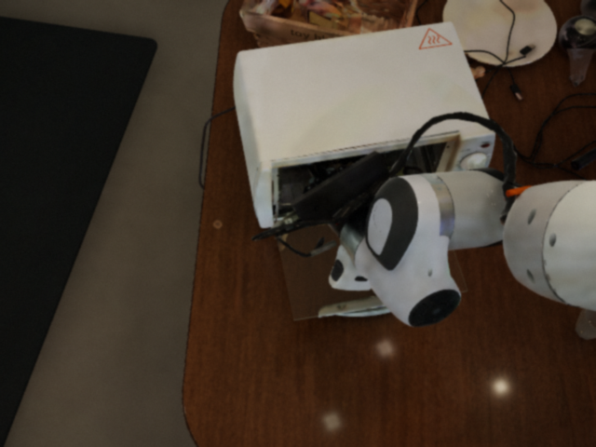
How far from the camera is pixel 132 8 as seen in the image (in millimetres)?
2435

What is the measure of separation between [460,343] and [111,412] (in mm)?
1056

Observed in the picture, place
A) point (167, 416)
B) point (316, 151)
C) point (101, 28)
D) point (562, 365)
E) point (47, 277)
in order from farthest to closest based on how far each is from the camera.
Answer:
point (101, 28)
point (47, 277)
point (167, 416)
point (562, 365)
point (316, 151)

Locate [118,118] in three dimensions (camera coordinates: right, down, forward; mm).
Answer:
(-566, -331, 2198)

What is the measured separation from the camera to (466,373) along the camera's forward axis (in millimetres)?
1050

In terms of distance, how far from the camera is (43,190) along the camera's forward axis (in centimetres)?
207.0

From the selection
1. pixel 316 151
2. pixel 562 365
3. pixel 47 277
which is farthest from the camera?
pixel 47 277

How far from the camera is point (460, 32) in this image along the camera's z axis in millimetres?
1360

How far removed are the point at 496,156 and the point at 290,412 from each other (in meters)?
0.578

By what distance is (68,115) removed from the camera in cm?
220.3

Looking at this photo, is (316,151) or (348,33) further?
(348,33)

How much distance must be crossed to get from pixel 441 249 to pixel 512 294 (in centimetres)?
36.8

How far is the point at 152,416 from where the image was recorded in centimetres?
177.3

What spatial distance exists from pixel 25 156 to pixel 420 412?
157.3 centimetres

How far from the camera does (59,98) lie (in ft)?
7.330

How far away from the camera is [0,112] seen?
7.237ft

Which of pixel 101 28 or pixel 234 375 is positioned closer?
pixel 234 375

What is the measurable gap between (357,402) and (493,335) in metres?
0.239

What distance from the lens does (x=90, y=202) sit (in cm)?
205.2

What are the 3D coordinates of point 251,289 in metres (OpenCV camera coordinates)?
(-0.074, 0.105, 1.112)

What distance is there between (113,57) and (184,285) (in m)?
0.870

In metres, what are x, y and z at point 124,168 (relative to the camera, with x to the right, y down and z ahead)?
(-0.530, -0.169, 2.124)

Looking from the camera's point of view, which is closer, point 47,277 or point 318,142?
point 318,142
